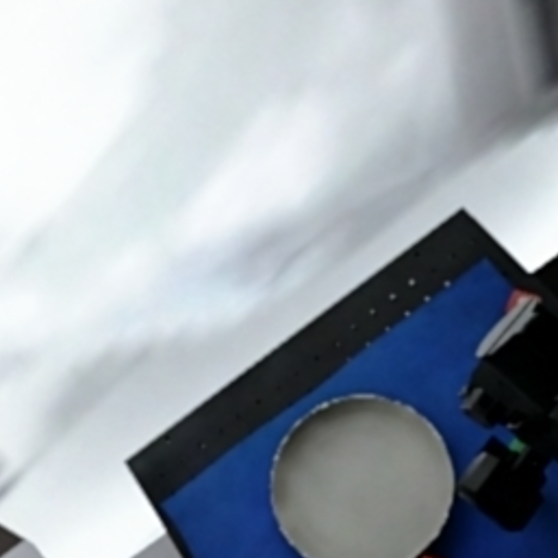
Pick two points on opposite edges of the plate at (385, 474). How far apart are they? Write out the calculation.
Physical size ≈ 19.9 cm
Edge pixels: (271, 485), (453, 485)
Apparent size = 453 − 271 = 182 px
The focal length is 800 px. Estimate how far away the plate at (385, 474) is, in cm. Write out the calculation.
Depth = focal length × physical size / apparent size = 800 × 19.9 / 182 = 87.5 cm
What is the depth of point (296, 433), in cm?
91.0
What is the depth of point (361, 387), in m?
0.93
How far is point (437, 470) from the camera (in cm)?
86.8
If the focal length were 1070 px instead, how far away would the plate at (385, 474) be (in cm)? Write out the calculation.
Depth = focal length × physical size / apparent size = 1070 × 19.9 / 182 = 117.0 cm
